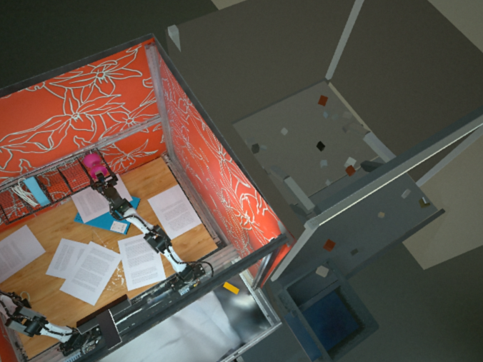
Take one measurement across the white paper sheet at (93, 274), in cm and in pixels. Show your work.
Real size ≈ 21.0 cm
Edge pixels: (75, 263), (107, 282)
Apparent size = sqrt((107 - 75)^2 + (282 - 263)^2) = 37 px
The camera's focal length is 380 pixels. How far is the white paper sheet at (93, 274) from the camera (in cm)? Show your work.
Depth = focal length * real size / apparent size = 380 * 21.0 / 37 = 215.7 cm
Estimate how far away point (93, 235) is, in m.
2.158
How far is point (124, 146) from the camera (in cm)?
213.9
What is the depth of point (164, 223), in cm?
222.7
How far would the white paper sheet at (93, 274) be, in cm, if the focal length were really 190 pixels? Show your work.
Depth = focal length * real size / apparent size = 190 * 21.0 / 37 = 107.8 cm
